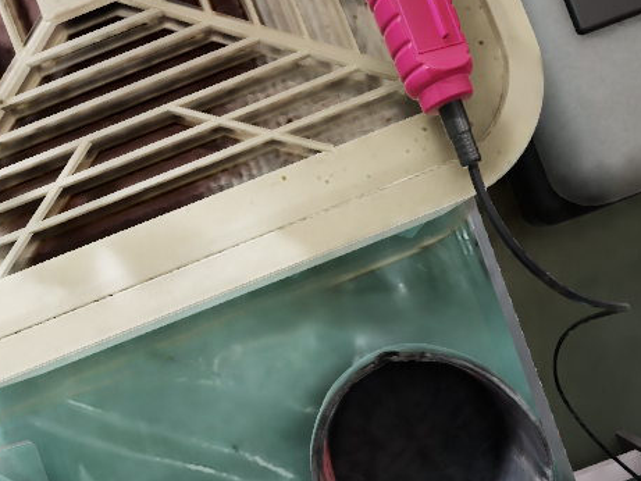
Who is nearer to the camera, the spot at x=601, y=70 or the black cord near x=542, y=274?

the black cord near x=542, y=274

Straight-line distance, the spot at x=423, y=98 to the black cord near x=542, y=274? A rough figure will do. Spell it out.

six centimetres

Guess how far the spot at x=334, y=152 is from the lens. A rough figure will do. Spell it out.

fourteen centimetres

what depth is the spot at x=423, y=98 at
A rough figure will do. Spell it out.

thirteen centimetres

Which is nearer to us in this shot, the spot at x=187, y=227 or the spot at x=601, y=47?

the spot at x=187, y=227

